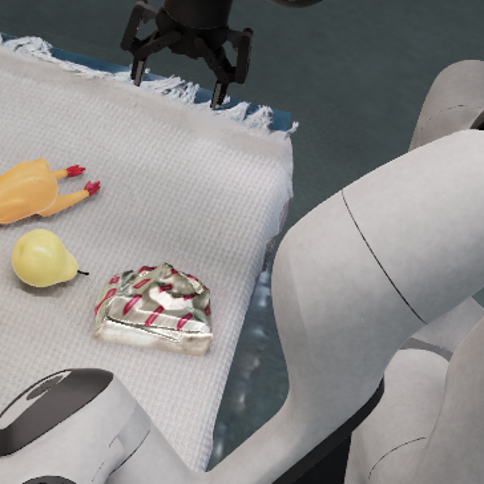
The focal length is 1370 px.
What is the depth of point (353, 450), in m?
1.250
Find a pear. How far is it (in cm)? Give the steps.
Position in the image: (41, 259)
Edge pixels: (21, 237), (59, 281)
Apparent span = √((59 - 21)² + (281 - 237)²) = 58 px
True span ≈ 7.5 cm
Distance = focal length · true span / apparent span = 1370 · 7.5 / 58 = 177.2 cm
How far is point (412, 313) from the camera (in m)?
0.906
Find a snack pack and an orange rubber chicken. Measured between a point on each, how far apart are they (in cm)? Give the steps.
Snack pack: pixel (129, 305), depth ≈ 174.2 cm
Orange rubber chicken: pixel (20, 200), depth ≈ 183.9 cm
Offset across the image ≈ 20.4 cm
Depth offset = 183.9 - 174.2 = 9.7 cm
Straight-line distance = √(offset across the image² + depth offset²) = √(20.4² + 9.7²) = 22.6 cm
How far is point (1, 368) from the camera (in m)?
1.684
